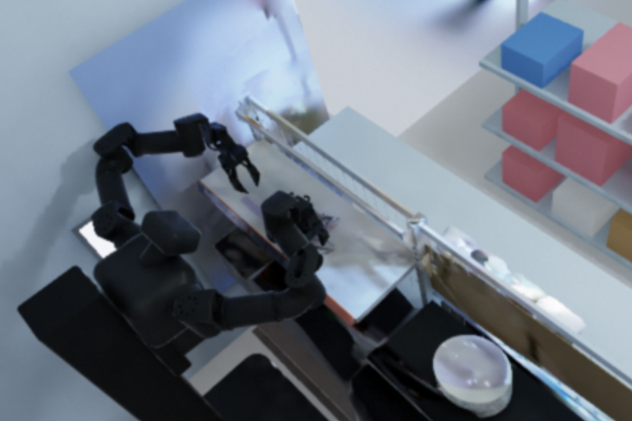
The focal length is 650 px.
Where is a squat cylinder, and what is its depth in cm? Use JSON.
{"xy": [480, 359], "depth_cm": 206.3}
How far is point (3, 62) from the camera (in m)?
1.88
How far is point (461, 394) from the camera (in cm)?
198.8
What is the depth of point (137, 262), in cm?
182.8
